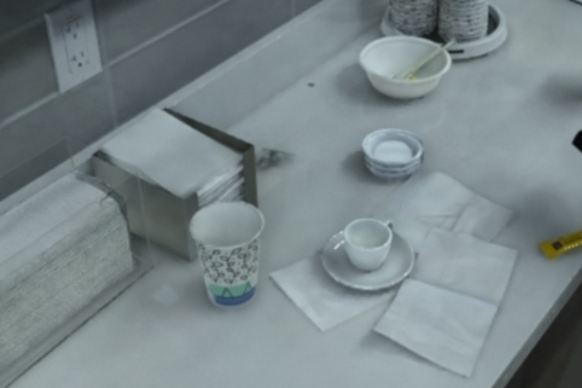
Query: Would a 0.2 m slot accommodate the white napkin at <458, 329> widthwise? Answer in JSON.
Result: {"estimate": true}
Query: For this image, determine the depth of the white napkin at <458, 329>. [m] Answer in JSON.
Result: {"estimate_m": 1.151}
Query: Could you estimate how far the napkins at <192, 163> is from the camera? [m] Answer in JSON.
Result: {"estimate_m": 1.250}
